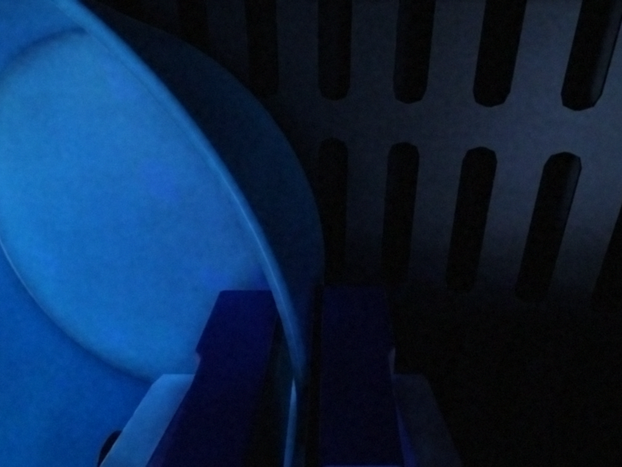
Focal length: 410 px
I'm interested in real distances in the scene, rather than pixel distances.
the spot at pixel (528,466) → the spot at pixel (531,122) length:
97 millimeters
closer to camera (the spot at pixel (98,368) vs the spot at pixel (432,264)):
The spot at pixel (432,264)
camera distance difference the spot at pixel (438,349) vs the spot at pixel (531,122):
49 millimeters
depth reading for the spot at pixel (22,236):
119 millimeters
Euclidean the spot at pixel (432,125)–the spot at pixel (438,349):
75 millimeters
the spot at pixel (528,466) camera range:
115 millimeters
